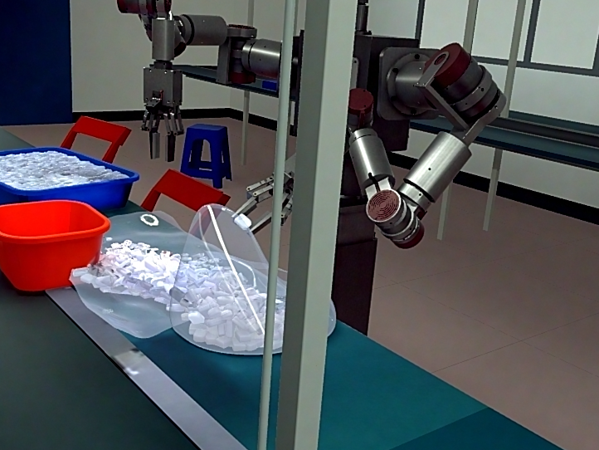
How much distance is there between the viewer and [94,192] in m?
1.945

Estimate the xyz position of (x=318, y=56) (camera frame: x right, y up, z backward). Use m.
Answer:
(0.018, 0.157, -0.659)

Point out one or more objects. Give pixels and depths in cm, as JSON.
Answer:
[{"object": "clear plastic sheet", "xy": [125, 306], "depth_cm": 137.7}, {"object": "red basket", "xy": [30, 258], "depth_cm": 139.3}, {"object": "red chair", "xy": [202, 192], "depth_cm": 245.3}, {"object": "clear bag", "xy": [228, 270], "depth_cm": 126.7}]

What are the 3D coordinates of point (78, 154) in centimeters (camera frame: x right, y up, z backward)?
(-70.6, 22.7, -225.9)

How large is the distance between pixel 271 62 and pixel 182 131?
427 millimetres

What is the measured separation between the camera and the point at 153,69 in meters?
1.611

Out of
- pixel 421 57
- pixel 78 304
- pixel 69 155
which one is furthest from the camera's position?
pixel 69 155

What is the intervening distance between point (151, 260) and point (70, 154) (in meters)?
0.895

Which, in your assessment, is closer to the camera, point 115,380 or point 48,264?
point 115,380

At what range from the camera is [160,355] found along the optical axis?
121.0 cm

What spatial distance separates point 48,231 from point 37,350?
473 mm

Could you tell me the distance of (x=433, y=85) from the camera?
55.75 inches

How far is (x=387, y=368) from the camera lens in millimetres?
1226

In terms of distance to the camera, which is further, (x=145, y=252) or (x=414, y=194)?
(x=145, y=252)

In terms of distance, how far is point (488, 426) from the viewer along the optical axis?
1.070 m

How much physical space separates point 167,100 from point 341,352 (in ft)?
2.374

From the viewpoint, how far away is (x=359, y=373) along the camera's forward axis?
3.942 feet

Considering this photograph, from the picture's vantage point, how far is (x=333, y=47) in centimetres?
65.4
